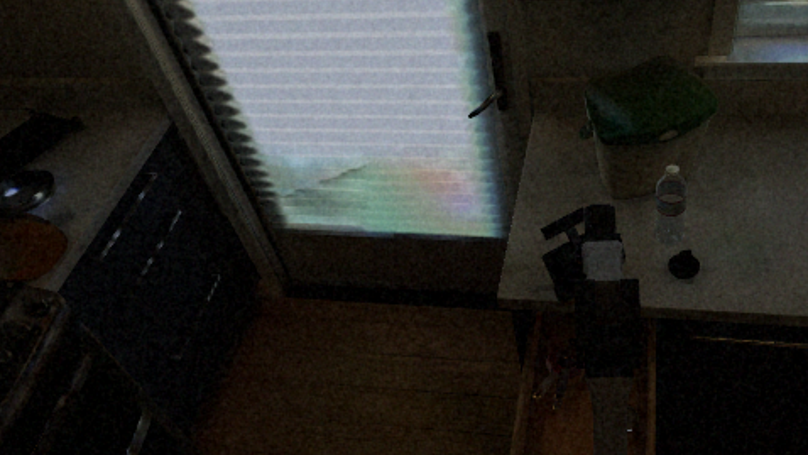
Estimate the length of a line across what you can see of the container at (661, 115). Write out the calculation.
Actual size ≈ 26.8 cm
Edge pixels: (595, 142), (718, 106)
Size in pixels = √((718 − 595)² + (142 − 106)²) = 128 px
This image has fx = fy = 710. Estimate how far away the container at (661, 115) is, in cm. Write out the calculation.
Distance = focal length × actual size / size in pixels = 710 × 26.8 / 128 = 148.7 cm
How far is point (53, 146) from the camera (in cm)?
208.1
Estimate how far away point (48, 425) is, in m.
1.571
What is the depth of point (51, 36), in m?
2.022
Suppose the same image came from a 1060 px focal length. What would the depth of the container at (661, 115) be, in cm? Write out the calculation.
Distance = focal length × actual size / size in pixels = 1060 × 26.8 / 128 = 221.9 cm
